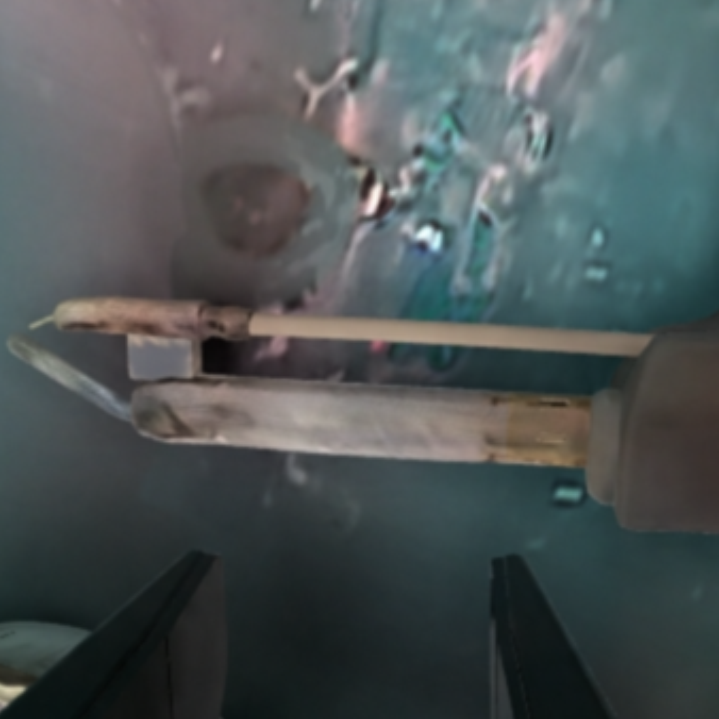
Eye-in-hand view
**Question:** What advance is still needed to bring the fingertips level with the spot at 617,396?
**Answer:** about 68 millimetres

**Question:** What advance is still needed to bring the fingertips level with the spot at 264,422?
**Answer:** about 72 millimetres

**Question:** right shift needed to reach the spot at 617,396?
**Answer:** yep

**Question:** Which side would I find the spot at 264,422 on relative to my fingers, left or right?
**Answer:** left

